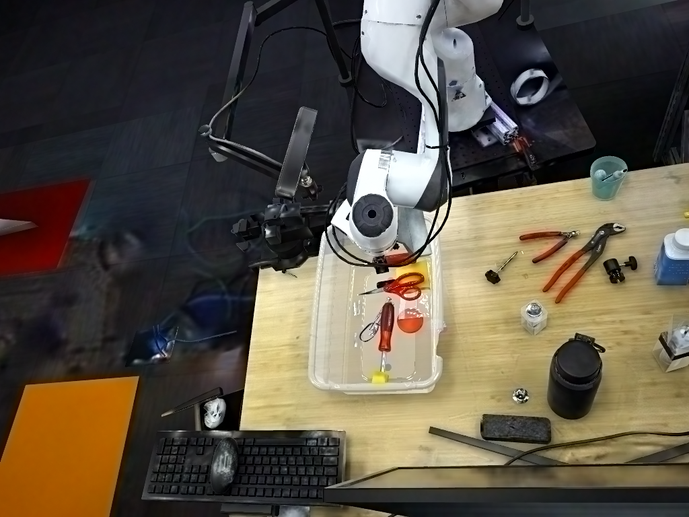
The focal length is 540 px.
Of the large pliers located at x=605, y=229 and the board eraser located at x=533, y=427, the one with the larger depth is the large pliers.
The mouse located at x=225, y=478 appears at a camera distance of 3.5 ft.
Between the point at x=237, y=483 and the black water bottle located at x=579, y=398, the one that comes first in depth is the black water bottle located at x=579, y=398.
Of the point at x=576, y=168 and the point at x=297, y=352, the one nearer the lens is the point at x=297, y=352.
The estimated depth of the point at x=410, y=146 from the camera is 4.9 ft.
